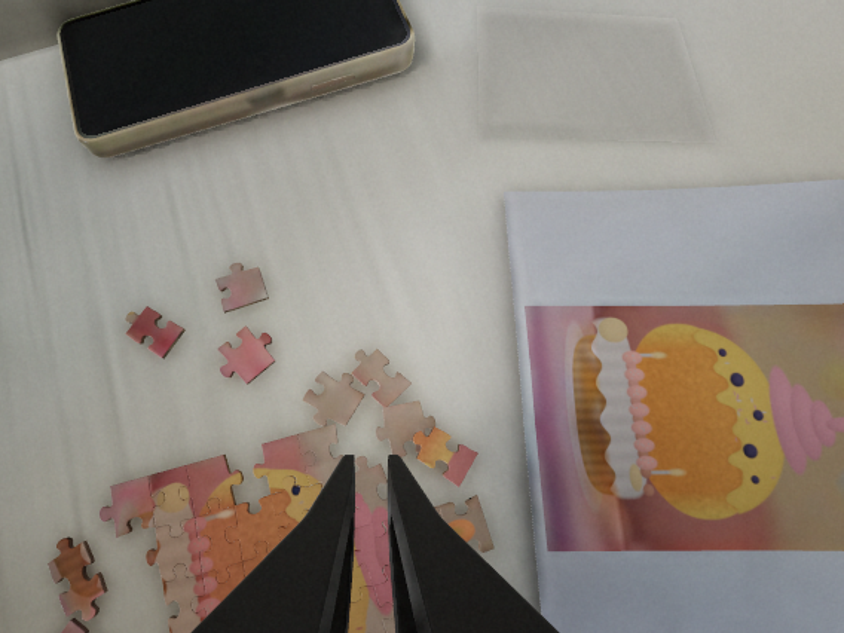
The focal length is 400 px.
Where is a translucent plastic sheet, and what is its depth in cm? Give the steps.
Location: (584, 98)
Opposite edges: (478, 71), (695, 77)
Apparent size = sqrt((695 - 478)^2 + (77 - 71)^2) = 217 px
Physical size ≈ 10.5 cm
Depth = focal length * physical size / apparent size = 400 * 10.5 / 217 = 19.4 cm
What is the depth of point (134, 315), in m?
0.172
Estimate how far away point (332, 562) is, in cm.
6.2
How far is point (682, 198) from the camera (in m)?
0.177
